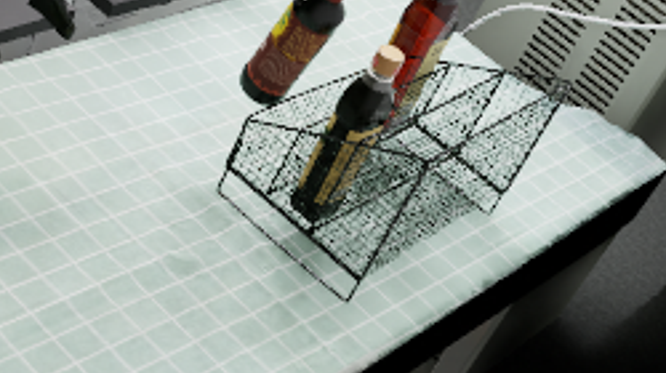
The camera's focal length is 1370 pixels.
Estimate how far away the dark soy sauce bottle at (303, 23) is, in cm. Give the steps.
Real size ≈ 6.1 cm
Endpoints: (285, 10), (327, 42)
Size in the image = √((327 − 285)² + (42 − 10)²) = 53 px
Distance from the camera = focal length × real size / size in the image = 1370 × 6.1 / 53 = 157.7 cm
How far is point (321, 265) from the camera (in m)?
1.699
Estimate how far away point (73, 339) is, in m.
1.449
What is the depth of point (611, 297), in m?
3.259
